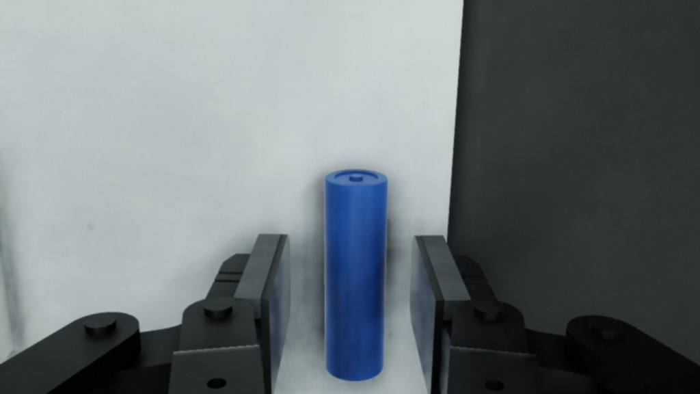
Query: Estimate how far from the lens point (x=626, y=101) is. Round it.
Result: 17cm
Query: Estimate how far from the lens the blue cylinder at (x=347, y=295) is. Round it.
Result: 16cm
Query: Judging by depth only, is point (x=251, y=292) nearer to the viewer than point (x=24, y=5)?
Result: yes
